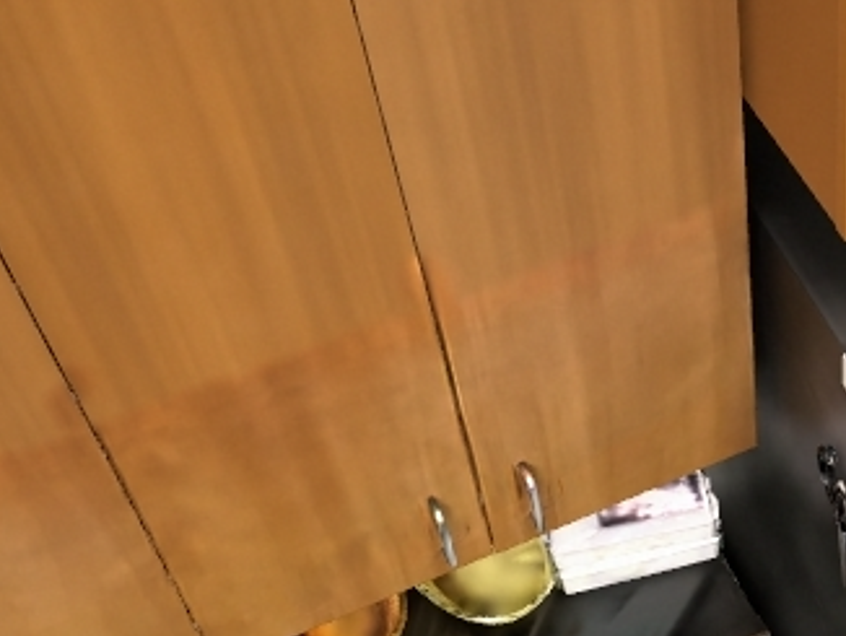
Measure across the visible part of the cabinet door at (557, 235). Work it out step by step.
Physical span: about 34.8 cm
Edge pixels: (420, 271), (745, 186)
Apparent span = sqrt((745 - 420)^2 + (271 - 186)^2) = 336 px
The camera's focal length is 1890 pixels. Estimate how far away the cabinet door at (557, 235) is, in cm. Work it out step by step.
Depth = focal length * physical span / apparent span = 1890 * 34.8 / 336 = 195.8 cm
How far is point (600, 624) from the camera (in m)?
2.383
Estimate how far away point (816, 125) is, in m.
1.673
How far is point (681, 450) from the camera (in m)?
2.225
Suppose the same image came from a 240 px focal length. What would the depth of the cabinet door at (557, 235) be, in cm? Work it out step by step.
Depth = focal length * physical span / apparent span = 240 * 34.8 / 336 = 24.9 cm
